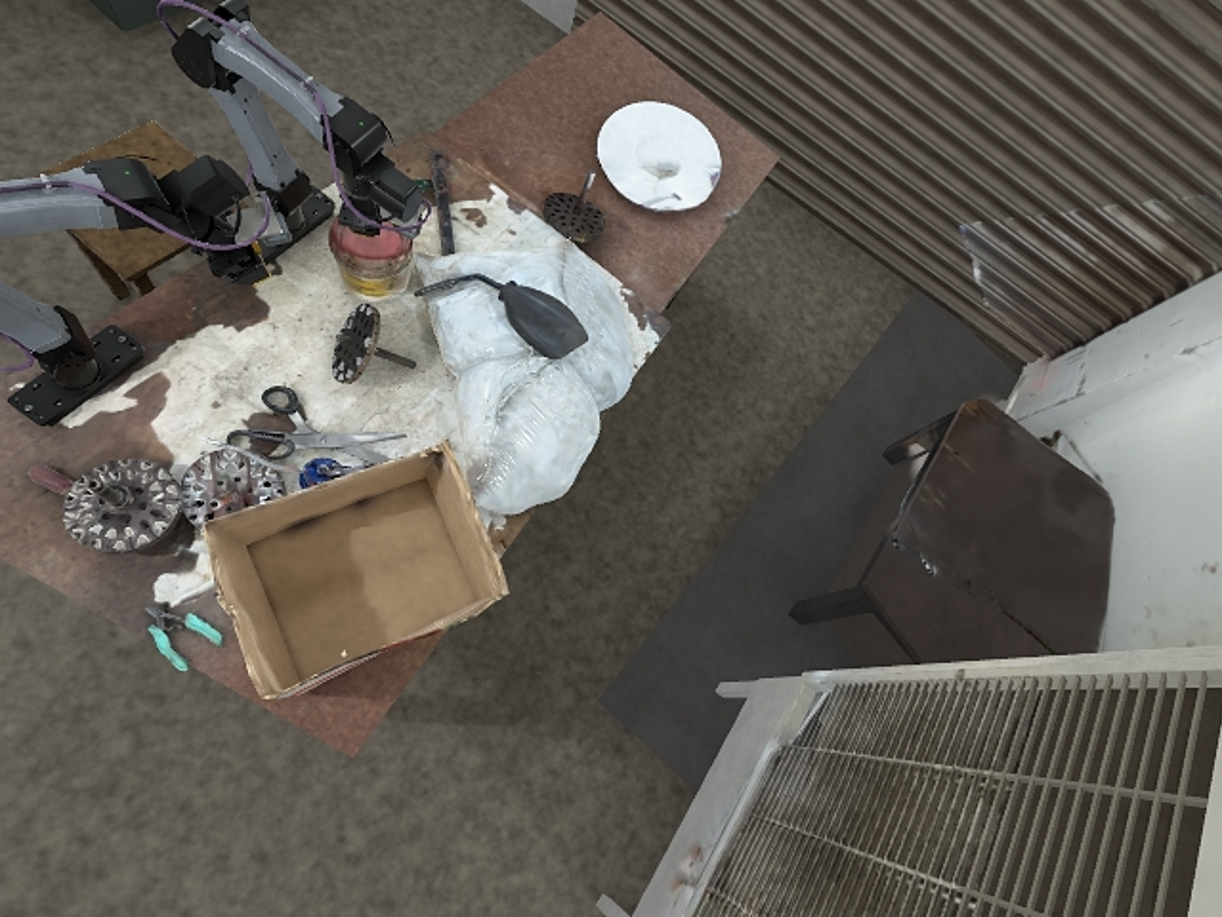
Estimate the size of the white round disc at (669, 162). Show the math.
True span: about 32.8 cm
Opposite edges: (601, 128), (715, 185)
Span in the image = sqrt((715 - 601)^2 + (185 - 128)^2) = 127 px
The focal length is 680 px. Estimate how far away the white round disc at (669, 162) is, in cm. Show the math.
Depth = focal length * true span / span in the image = 680 * 32.8 / 127 = 175.6 cm
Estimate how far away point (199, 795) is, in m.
1.715
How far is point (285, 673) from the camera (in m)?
1.076
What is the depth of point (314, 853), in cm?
175.2
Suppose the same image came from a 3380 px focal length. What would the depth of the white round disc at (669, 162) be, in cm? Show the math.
Depth = focal length * true span / span in the image = 3380 * 32.8 / 127 = 872.9 cm
